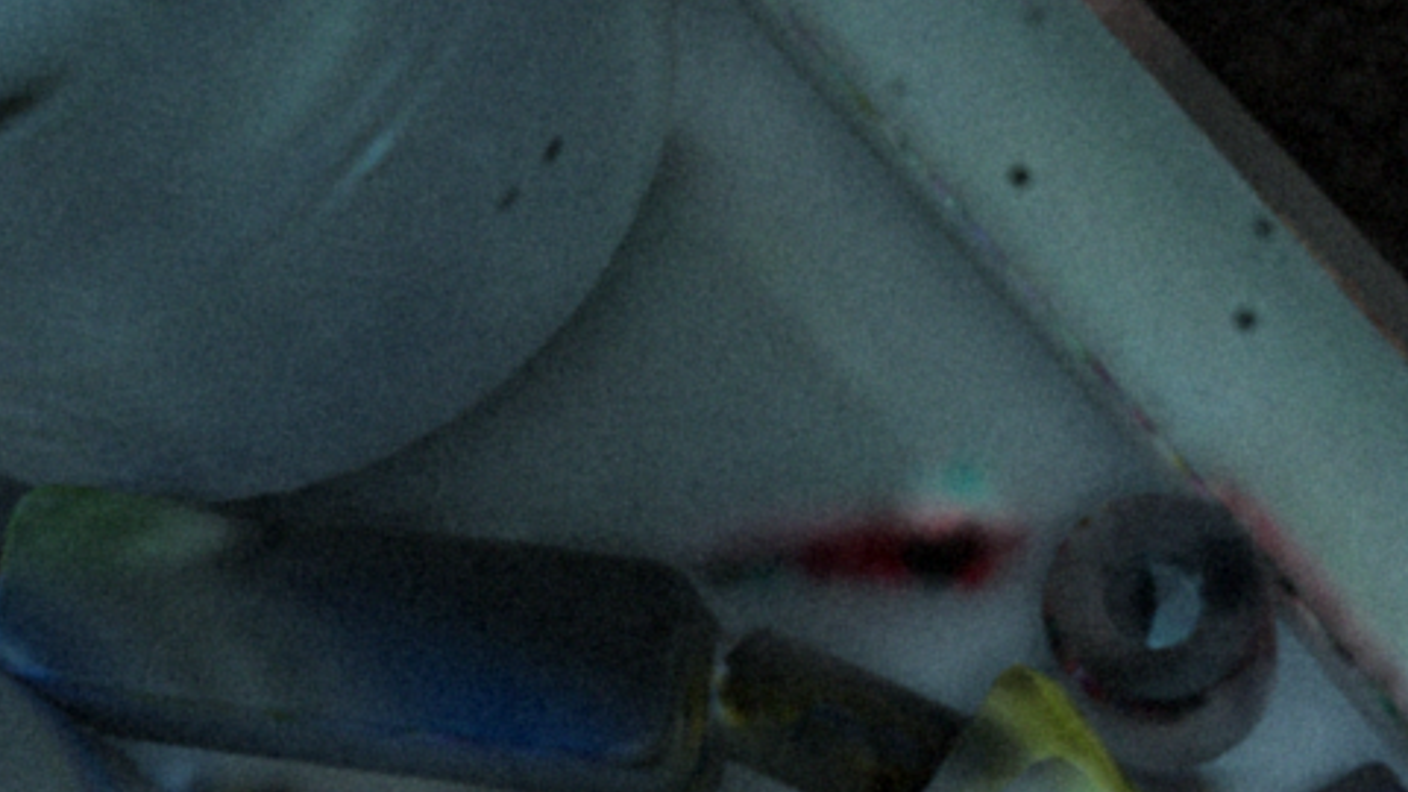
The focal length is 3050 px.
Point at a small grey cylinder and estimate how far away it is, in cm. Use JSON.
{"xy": [1174, 611], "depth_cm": 20.6}
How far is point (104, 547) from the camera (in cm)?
20.8
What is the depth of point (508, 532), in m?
0.23
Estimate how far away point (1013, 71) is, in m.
0.22
